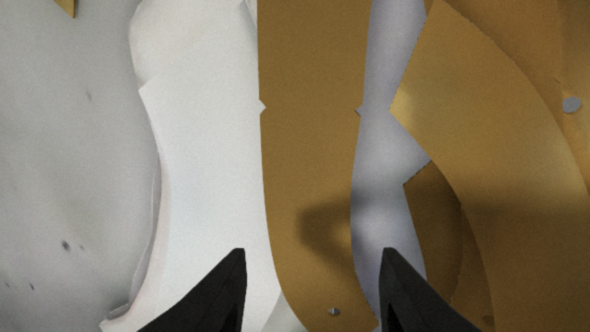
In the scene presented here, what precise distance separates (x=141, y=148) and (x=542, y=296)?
158 millimetres

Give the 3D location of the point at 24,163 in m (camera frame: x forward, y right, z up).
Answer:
(0.212, -0.142, 0.001)

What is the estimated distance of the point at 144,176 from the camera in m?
0.181

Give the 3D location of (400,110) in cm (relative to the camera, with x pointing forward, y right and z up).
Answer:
(11.2, 2.9, 1.5)

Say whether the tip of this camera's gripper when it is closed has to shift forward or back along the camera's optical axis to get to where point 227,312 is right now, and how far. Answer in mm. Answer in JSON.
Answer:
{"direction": "back", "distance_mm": 21}

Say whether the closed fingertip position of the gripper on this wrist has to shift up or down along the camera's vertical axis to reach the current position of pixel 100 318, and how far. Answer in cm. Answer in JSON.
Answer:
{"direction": "down", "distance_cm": 6.9}

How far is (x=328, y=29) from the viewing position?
0.348 ft

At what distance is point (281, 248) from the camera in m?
0.145

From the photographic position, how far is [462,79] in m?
0.103

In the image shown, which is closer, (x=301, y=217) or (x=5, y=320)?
(x=301, y=217)

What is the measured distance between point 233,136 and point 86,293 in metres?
0.184

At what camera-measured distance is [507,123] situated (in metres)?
0.105

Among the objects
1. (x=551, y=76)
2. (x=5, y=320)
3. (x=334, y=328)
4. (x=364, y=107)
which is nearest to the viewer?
(x=551, y=76)

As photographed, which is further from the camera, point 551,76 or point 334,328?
point 334,328

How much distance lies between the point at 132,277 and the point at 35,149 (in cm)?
8.3

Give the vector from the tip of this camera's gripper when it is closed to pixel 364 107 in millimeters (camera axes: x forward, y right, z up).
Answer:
(11, 17, 47)

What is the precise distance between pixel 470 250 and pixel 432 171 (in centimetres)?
3.0

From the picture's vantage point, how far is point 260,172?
0.448 ft

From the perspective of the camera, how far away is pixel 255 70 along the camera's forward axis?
4.70 inches

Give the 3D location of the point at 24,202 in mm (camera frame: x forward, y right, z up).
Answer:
(229, -154, -21)

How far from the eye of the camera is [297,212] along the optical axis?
0.448 ft

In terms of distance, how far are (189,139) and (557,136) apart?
0.363 feet

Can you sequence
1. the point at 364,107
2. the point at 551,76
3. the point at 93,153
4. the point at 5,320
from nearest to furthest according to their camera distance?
1. the point at 551,76
2. the point at 364,107
3. the point at 93,153
4. the point at 5,320

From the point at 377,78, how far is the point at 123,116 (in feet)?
0.352

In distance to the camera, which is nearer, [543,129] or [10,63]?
[543,129]

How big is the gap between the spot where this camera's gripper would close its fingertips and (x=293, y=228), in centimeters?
2.6

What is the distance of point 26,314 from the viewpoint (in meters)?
0.301
